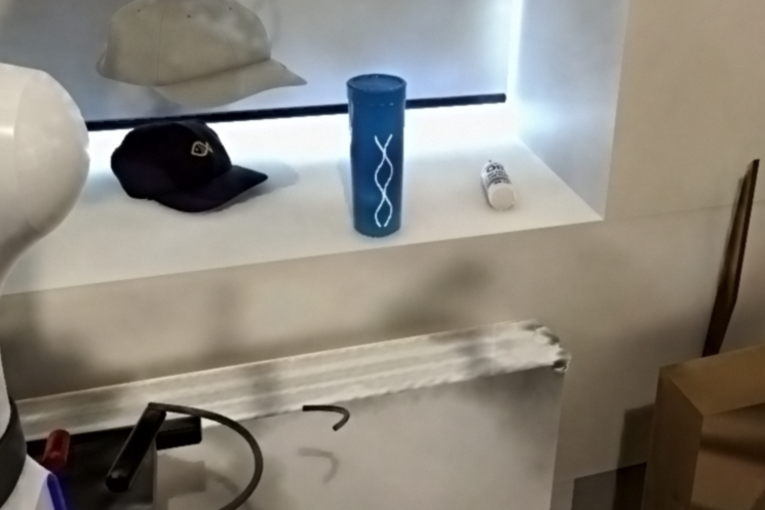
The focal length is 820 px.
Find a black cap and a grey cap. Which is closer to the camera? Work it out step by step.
Black cap: at (140, 164), depth ≈ 121.7 cm
Grey cap: at (181, 30), depth ≈ 95.1 cm
Compare the depths: 95.1 < 121.7
Closer: grey cap
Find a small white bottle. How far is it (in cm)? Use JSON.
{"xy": [497, 190], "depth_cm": 122.7}
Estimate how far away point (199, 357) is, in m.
1.089
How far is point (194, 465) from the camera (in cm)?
101.1
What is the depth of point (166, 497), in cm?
101.6
